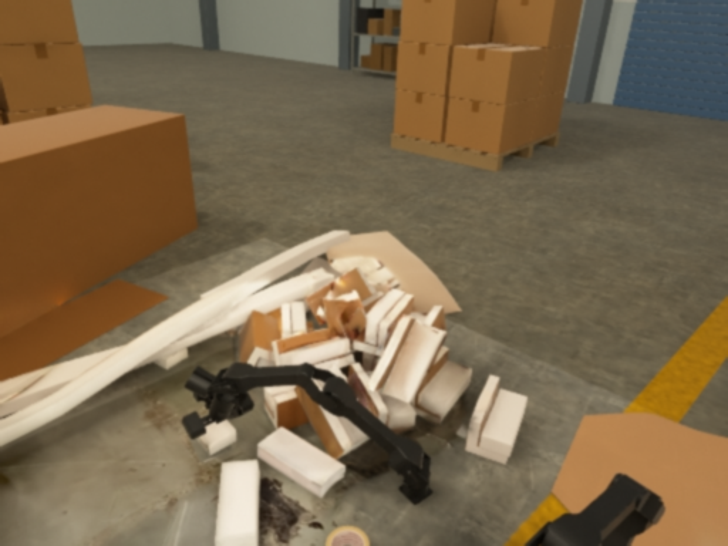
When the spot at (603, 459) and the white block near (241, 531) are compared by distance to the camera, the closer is the white block near (241, 531).
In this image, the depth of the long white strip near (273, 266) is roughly two hundred nineteen centimetres.
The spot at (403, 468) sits one hundred thirty-one centimetres from the camera.
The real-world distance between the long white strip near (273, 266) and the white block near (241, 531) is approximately one hundred fifteen centimetres.
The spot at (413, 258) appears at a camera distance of two hundred thirty-five centimetres.
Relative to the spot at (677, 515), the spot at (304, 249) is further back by one hundred five centimetres.
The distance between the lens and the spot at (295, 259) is two hundred thirty-one centimetres.
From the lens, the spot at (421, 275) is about two hundred eighteen centimetres away.
